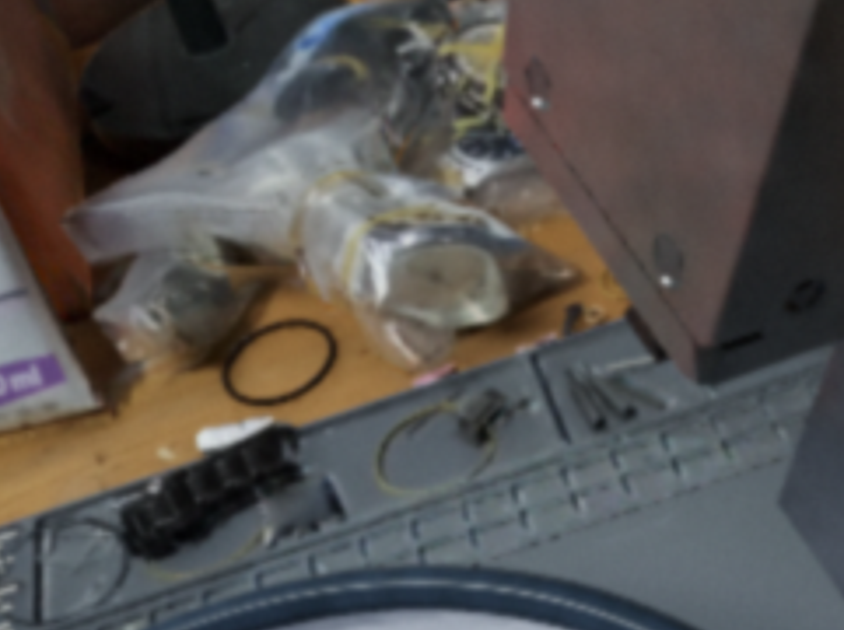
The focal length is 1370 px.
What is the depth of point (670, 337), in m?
0.133
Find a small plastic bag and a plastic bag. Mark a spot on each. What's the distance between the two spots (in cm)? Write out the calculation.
Small plastic bag: pixel (145, 330), depth ≈ 41.8 cm
Plastic bag: pixel (243, 183), depth ≈ 42.5 cm
Offset in the image plane ≈ 5.4 cm
Depth offset = 42.5 - 41.8 = 0.7 cm
Straight-line distance = √(offset in the image plane² + depth offset²) = √(5.4² + 0.7²) = 5.4 cm
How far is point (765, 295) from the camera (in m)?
0.125
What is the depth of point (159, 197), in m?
0.410
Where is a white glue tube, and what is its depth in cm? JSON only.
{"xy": [1, 372], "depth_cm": 41.3}
